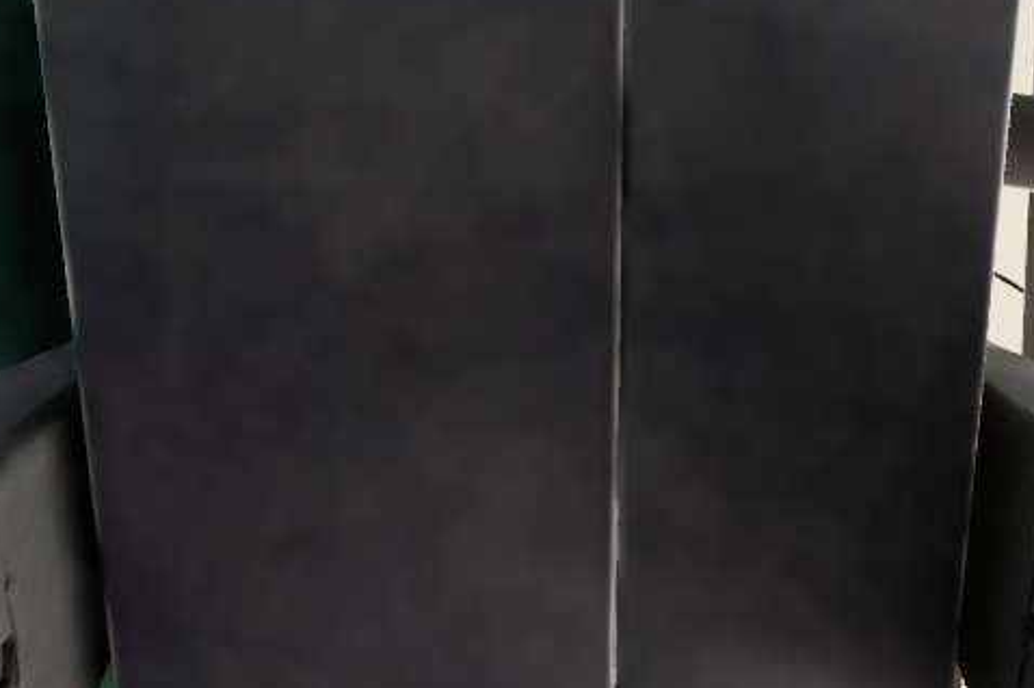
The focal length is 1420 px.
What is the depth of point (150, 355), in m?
0.08
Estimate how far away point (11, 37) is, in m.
0.13
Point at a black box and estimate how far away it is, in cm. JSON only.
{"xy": [541, 241], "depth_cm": 7.6}
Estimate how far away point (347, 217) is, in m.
0.08
